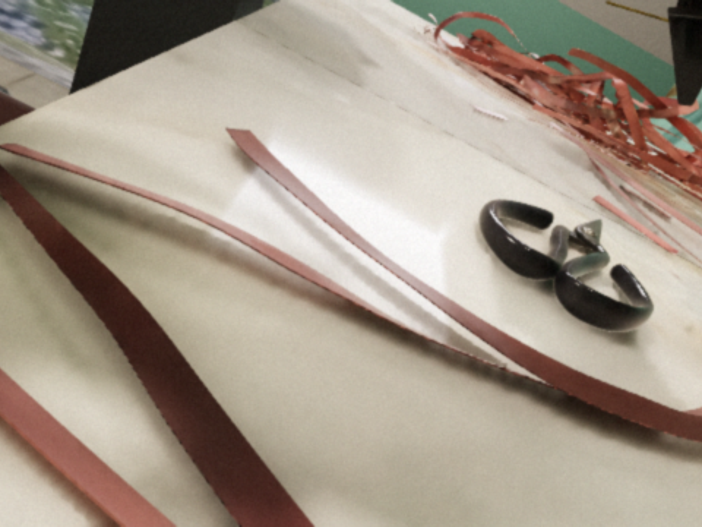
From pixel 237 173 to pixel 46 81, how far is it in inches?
49.39

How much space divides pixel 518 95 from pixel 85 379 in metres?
0.67

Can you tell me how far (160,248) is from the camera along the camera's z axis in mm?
152

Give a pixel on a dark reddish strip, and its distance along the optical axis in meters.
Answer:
(231,467), 0.102 meters

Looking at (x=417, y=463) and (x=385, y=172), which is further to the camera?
(x=385, y=172)

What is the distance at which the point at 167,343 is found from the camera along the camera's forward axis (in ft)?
0.38

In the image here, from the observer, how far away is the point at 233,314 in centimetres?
14.4

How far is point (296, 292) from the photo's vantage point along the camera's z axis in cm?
16.5

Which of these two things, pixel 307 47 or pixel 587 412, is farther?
pixel 307 47

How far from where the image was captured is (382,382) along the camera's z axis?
150mm

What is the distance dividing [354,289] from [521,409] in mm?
57

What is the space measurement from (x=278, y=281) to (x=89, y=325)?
5.5 cm

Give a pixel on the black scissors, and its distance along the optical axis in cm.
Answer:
(503, 246), 24.7 cm

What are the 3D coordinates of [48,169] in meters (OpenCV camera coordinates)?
(-0.077, -0.024, 0.156)

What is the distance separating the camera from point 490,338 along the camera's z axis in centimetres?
17.7

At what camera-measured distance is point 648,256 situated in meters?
0.38

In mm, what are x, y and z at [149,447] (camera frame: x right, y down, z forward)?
(-34, 31, 104)

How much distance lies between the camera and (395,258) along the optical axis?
211mm

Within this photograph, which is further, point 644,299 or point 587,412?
point 644,299
